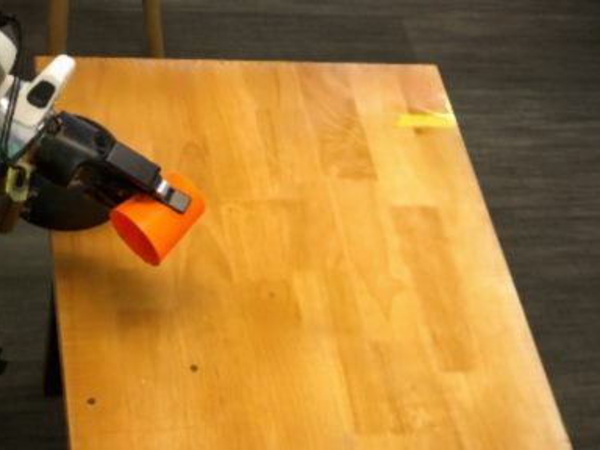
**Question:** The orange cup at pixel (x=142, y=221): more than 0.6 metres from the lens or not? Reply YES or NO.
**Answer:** YES

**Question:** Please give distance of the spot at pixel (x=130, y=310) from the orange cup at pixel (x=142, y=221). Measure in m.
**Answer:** 0.22 metres

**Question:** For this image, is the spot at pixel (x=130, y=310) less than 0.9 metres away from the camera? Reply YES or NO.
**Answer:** NO

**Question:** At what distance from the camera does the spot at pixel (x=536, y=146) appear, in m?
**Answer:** 3.00 metres

